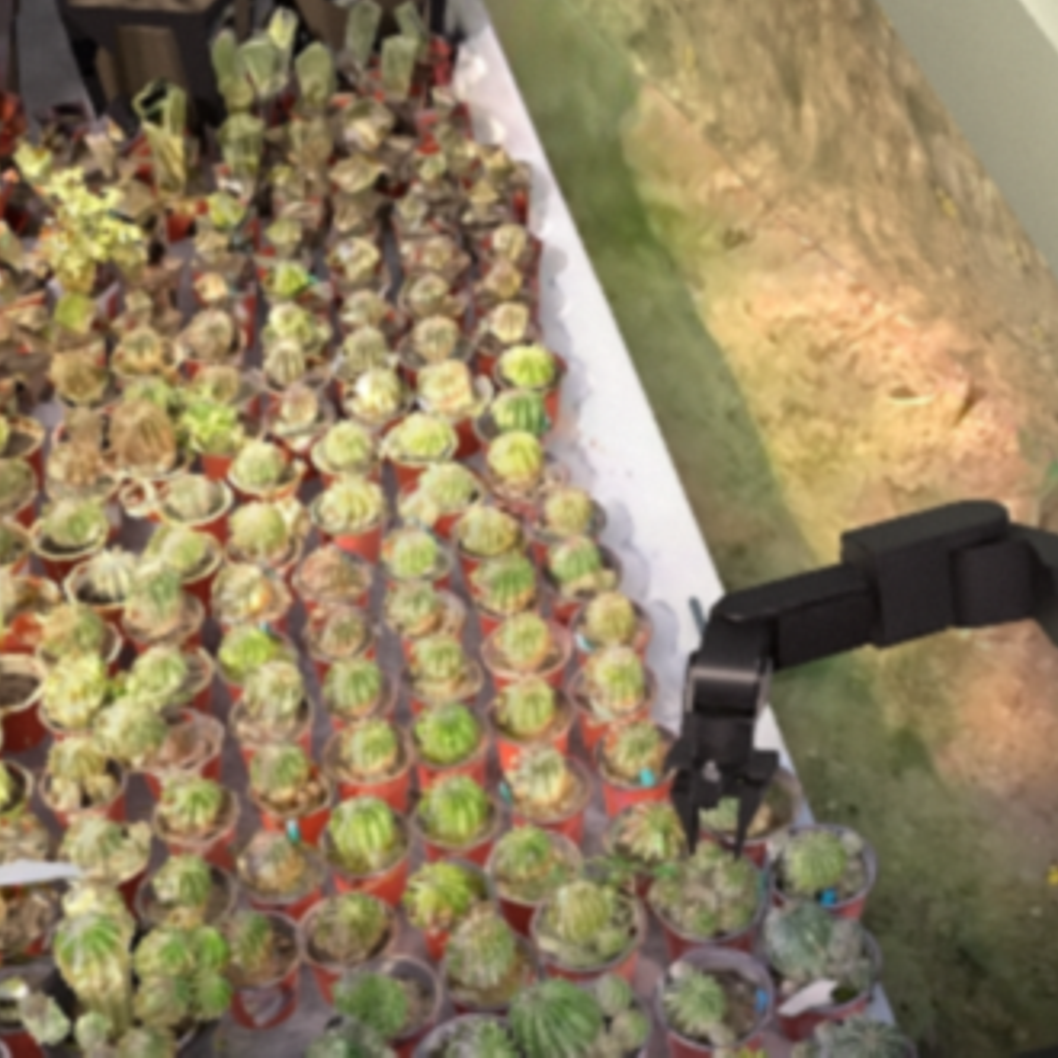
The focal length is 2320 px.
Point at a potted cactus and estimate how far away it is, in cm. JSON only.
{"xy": [184, 963], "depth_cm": 208.6}
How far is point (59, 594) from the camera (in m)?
2.62
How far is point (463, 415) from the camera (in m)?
2.89
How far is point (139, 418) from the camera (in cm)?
275.6
